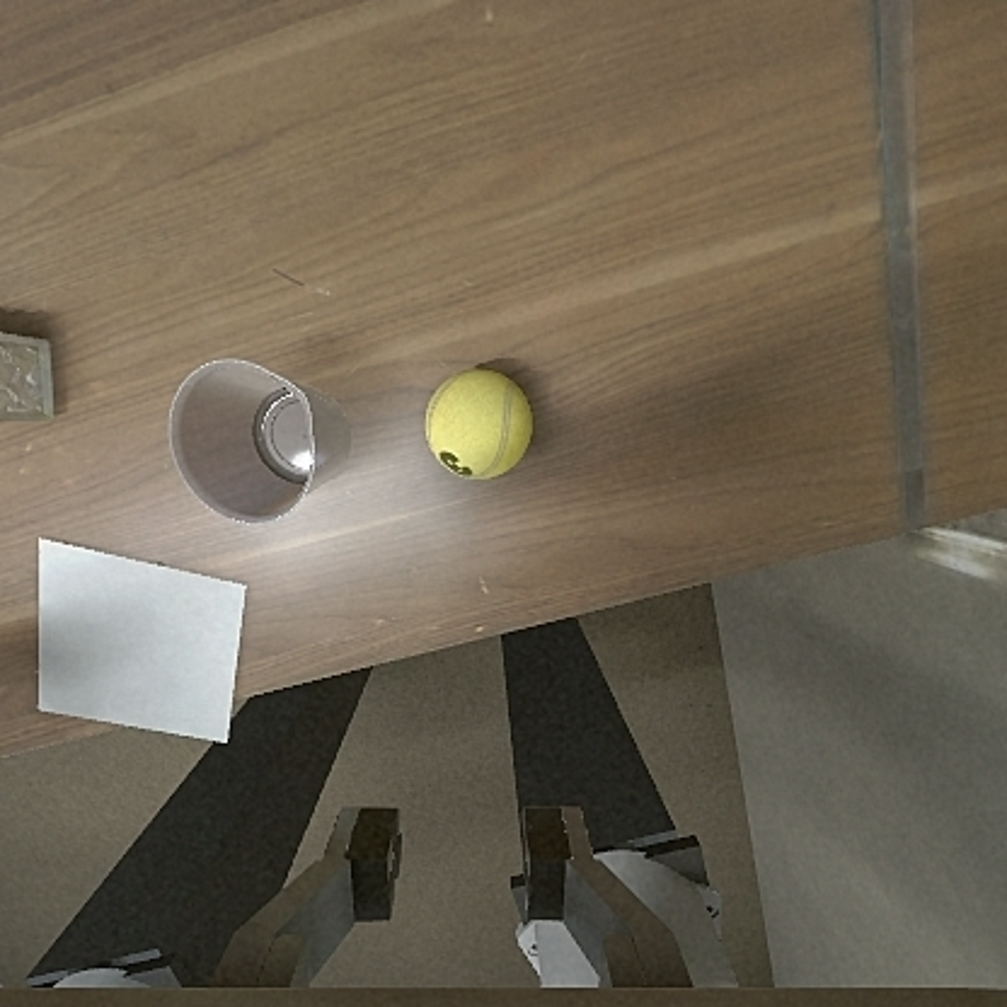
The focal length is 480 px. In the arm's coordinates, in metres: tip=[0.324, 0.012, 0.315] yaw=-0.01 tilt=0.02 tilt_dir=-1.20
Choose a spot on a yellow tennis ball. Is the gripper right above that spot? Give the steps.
Yellow tennis ball: at (480, 429)
Going straight down, the gripper lands at: (472, 555)
Offset right in the image ~ 0.005 m
Offset up in the image ~ 0.095 m
Image right, in the arm's axes = (cos(yaw), sin(yaw)) = (cos(-0.01), sin(-0.01)) = (1.000, -0.010)
Image up, in the arm's axes = (-sin(yaw), cos(yaw)) = (0.010, 1.000)
Move = offset right * image right + offset up * image up = 0.005 * (1.000, -0.010) + 0.095 * (0.010, 1.000) = (0.006, 0.095) m
New position = tip + move = (0.324, 0.012) + (0.006, 0.095) = (0.330, 0.107) m
Distance to move = sqrt(0.006**2 + 0.095**2) = 0.095 m
Lined up (within 0.02 m)? 0.095 >= 0.02, so no
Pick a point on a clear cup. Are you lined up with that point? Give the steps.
Clear cup: at (284, 436)
Going straight down, the gripper lands at: (472, 555)
Offset right in the image ~ -0.130 m
Offset up in the image ~ 0.088 m
Image right, in the arm's axes = (cos(yaw), sin(yaw)) = (cos(-0.01), sin(-0.01)) = (1.000, -0.010)
Image up, in the arm's axes = (-sin(yaw), cos(yaw)) = (0.010, 1.000)
Move = offset right * image right + offset up * image up = -0.130 * (1.000, -0.010) + 0.088 * (0.010, 1.000) = (-0.129, 0.089) m
New position = tip + move = (0.324, 0.012) + (-0.129, 0.089) = (0.195, 0.101) m
Distance to move = sqrt((-0.129)**2 + 0.089**2) = 0.157 m
Lined up (within 0.02 m)? 0.157 >= 0.02, so no
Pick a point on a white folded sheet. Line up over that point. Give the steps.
White folded sheet: at (117, 611)
Going straight down, the gripper lands at: (472, 555)
Offset right in the image ~ -0.270 m
Offset up in the image ~ -0.042 m
Image right, in the arm's axes = (cos(yaw), sin(yaw)) = (cos(-0.01), sin(-0.01)) = (1.000, -0.010)
Image up, in the arm's axes = (-sin(yaw), cos(yaw)) = (0.010, 1.000)
Move = offset right * image right + offset up * image up = -0.270 * (1.000, -0.010) + (-0.042) * (0.010, 1.000) = (-0.270, -0.039) m
New position = tip + move = (0.324, 0.012) + (-0.270, -0.039) = (0.054, -0.027) m
Distance to move = sqrt((-0.270)**2 + (-0.039)**2) = 0.273 m
Lined up before moving (within 0.02 m)? 0.273 >= 0.02, so no
